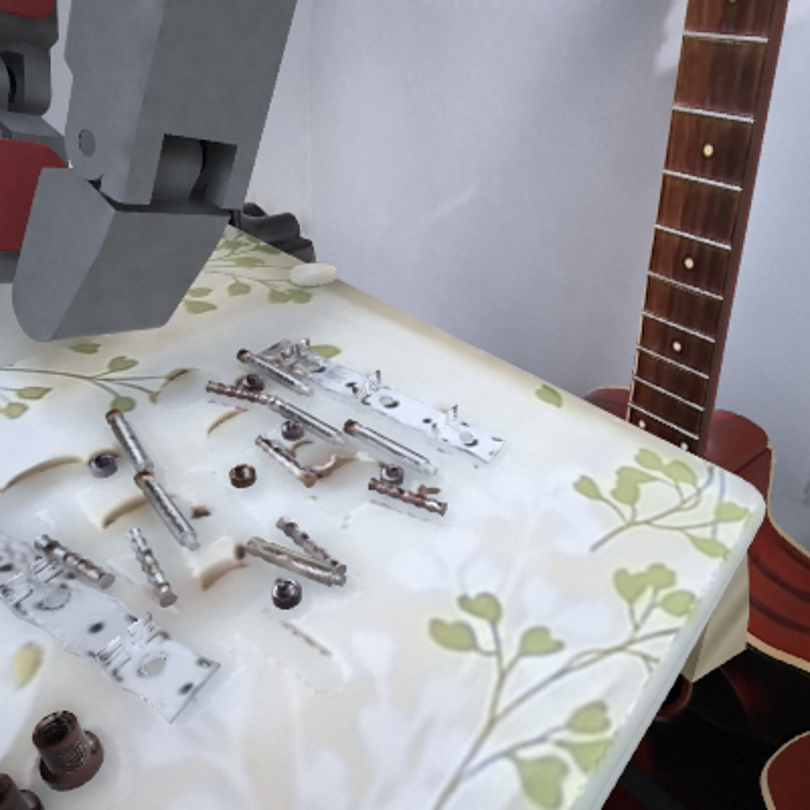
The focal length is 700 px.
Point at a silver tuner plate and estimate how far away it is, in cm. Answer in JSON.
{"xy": [33, 574], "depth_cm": 17.6}
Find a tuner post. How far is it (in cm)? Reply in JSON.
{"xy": [371, 440], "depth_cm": 22.9}
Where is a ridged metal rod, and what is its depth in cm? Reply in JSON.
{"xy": [163, 594], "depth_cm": 17.6}
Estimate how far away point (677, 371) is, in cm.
38.7
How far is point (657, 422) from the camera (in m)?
0.413
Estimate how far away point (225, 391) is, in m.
0.242
